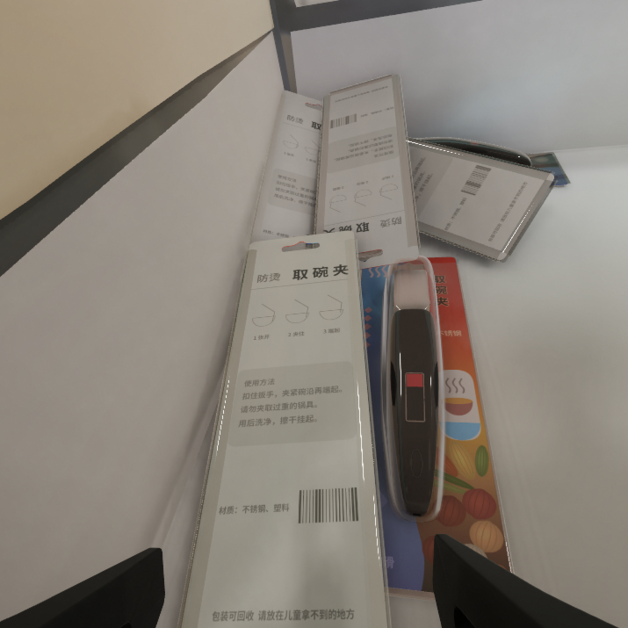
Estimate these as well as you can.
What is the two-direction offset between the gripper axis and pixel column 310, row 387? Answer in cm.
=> Left by 0.2 cm, then up by 1.8 cm
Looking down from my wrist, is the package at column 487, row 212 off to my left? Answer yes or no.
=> No
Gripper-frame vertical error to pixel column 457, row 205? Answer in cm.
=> Up by 12.7 cm
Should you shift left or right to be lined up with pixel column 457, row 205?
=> Right
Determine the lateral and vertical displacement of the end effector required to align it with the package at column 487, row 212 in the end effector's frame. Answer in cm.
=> Right by 12.5 cm, then up by 11.9 cm
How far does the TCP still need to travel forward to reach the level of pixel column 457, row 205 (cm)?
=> 22.1 cm
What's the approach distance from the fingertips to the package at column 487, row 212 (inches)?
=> 8.2 in
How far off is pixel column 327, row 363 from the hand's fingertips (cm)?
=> 10.5 cm
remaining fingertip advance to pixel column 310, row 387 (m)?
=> 0.092 m
